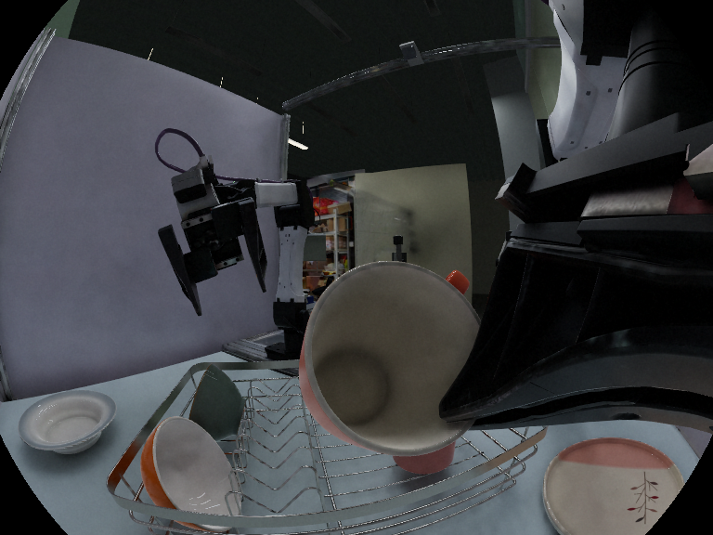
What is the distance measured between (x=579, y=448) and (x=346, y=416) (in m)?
0.357

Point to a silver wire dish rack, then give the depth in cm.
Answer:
(388, 504), 13.4 cm

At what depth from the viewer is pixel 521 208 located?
0.271 ft

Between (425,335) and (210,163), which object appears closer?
(425,335)

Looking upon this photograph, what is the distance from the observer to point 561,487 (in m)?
0.175

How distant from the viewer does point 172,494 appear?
0.150 m

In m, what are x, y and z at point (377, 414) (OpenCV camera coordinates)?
(0.015, 0.102, 0.169)

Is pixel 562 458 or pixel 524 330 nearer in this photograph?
pixel 524 330

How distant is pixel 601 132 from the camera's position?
0.491 feet

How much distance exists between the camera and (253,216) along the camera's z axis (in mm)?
341

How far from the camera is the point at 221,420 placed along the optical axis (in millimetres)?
268

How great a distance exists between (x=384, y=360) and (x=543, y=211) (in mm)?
147

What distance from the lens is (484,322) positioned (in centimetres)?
10.2

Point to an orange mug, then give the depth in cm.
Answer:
(386, 371), 18.8 cm

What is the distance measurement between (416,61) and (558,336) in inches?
38.34

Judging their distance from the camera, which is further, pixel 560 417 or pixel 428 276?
pixel 428 276

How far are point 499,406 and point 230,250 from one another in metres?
0.398

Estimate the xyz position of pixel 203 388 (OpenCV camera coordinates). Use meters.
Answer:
(-0.185, 0.146, 0.269)

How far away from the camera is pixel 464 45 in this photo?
2.031ft
